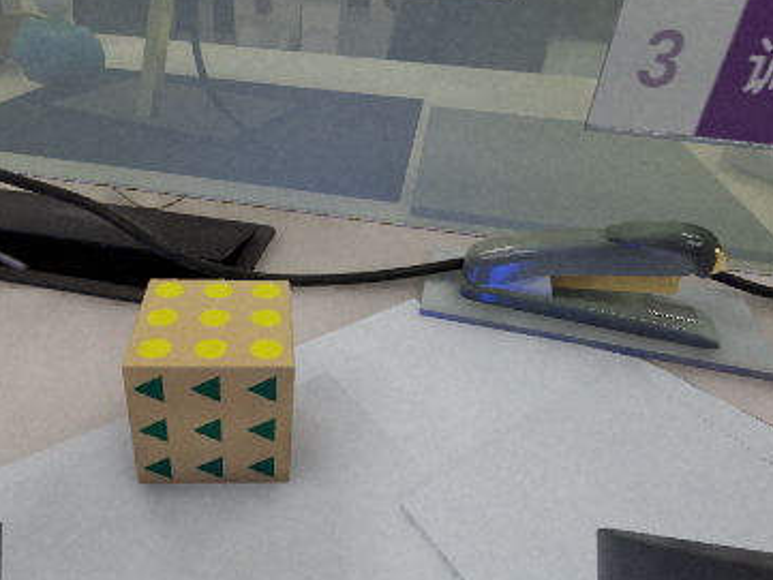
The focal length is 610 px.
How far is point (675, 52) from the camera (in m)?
0.340
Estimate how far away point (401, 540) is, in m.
0.214
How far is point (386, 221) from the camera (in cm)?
44.4
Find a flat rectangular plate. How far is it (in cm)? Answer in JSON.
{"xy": [437, 300], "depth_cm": 34.3}
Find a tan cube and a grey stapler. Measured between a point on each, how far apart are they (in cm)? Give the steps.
Tan cube: at (238, 352), depth ≈ 20.8 cm
Grey stapler: at (658, 253), depth ≈ 30.1 cm
Difference across the image ≈ 20.2 cm
Depth difference = 30.1 − 20.8 = 9.3 cm
Straight-line distance = √(difference across the image² + depth difference²) = √(20.2² + 9.3²) = 22.2 cm
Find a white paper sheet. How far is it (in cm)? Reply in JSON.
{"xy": [407, 358], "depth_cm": 30.4}
